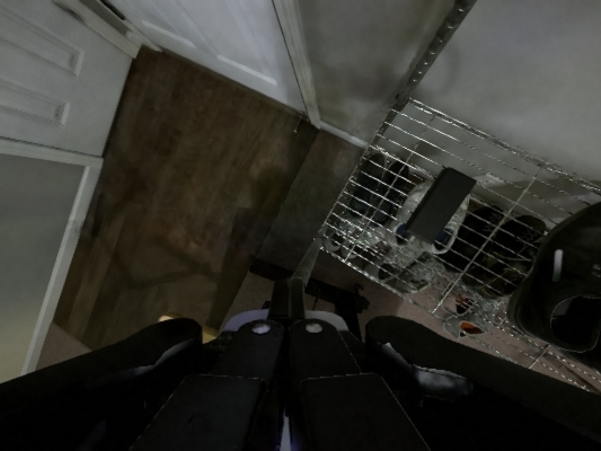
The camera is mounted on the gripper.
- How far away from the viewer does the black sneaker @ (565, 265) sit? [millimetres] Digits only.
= 438
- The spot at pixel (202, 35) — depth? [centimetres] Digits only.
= 79.3
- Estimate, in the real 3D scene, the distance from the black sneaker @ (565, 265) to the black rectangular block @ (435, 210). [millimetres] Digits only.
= 241
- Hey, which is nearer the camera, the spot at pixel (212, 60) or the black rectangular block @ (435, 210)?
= black rectangular block @ (435, 210)
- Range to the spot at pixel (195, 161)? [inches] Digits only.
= 48.3
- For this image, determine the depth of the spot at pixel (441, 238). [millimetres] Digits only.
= 895
